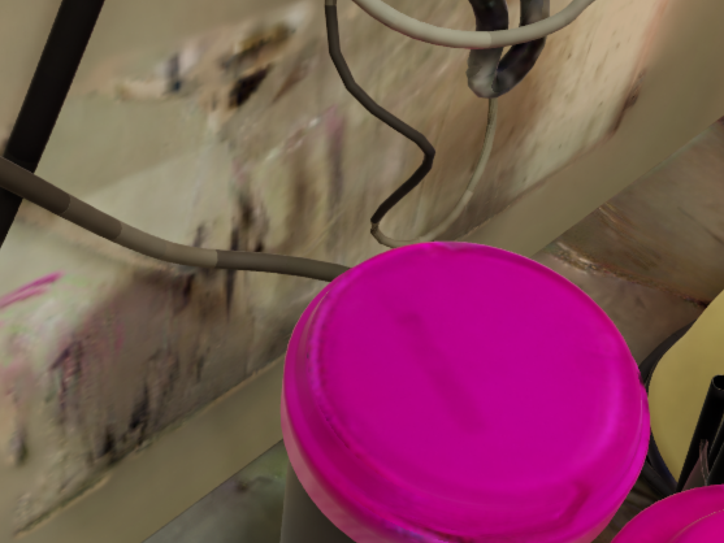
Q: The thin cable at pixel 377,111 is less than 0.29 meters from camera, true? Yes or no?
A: No
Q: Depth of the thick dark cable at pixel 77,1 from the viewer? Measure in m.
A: 0.345
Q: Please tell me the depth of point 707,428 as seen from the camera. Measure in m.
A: 0.370
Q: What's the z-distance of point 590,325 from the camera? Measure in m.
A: 0.325
